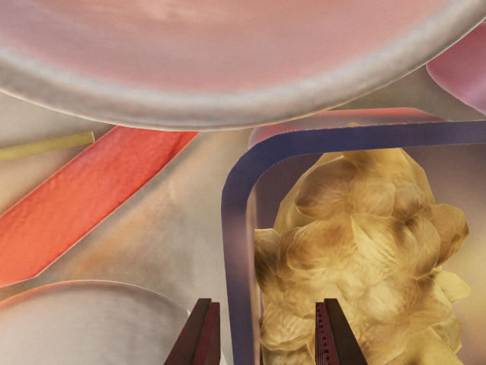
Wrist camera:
Operator: Is the red utensil at (58, 228) beyond where the jaws end up after a 30 mm advance along their pointing direction?
Robot: yes
Operator: Is the wooden chopstick at (22, 151) beyond where the jaws end up after a 100 mm advance along their pointing direction?
Robot: no
Operator: Is the surface at (124, 160) beyond where the jaws end up after a 40 mm advance along their pointing direction?
Robot: yes
